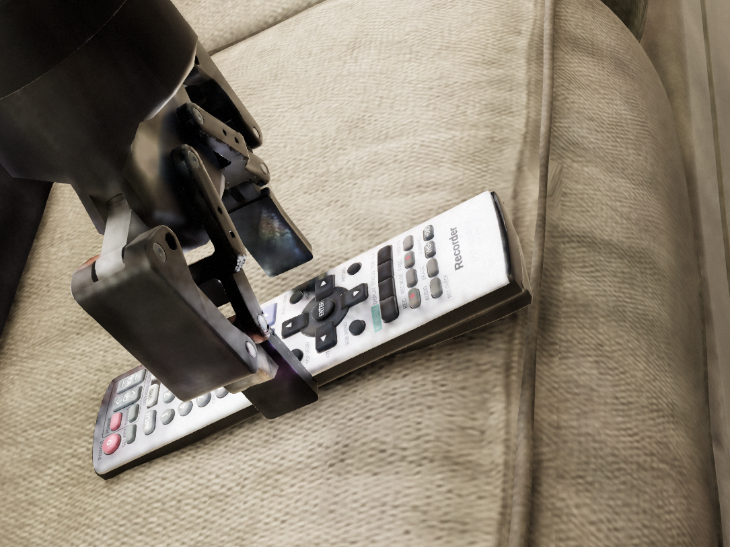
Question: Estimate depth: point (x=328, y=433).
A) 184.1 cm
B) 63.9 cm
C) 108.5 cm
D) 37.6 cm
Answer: D) 37.6 cm

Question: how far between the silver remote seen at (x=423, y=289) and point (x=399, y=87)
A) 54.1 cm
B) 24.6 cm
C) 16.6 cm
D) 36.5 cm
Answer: C) 16.6 cm

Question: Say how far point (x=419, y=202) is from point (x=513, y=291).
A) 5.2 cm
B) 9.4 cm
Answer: B) 9.4 cm

